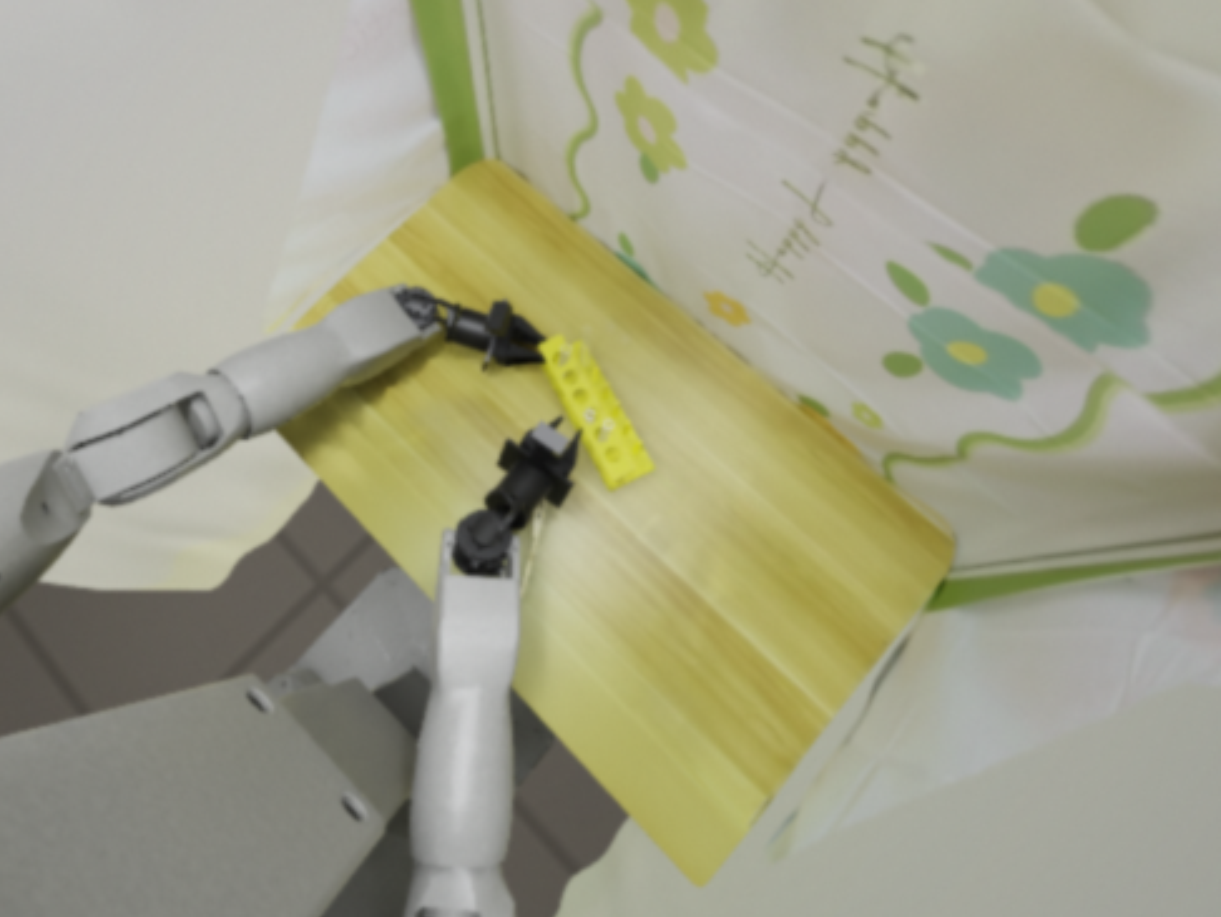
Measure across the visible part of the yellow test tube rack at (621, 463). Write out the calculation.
Real span: about 24.6 cm
Edge pixels: (554, 336), (632, 481)
Apparent span = sqrt((632 - 554)^2 + (481 - 336)^2) = 165 px
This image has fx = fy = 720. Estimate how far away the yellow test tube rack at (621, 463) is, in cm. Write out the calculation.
Depth = focal length * real span / apparent span = 720 * 24.6 / 165 = 107.3 cm
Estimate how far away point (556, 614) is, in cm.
103.5
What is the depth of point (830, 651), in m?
1.005
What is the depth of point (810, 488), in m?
1.071
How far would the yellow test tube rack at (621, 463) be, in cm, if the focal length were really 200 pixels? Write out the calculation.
Depth = focal length * real span / apparent span = 200 * 24.6 / 165 = 29.8 cm
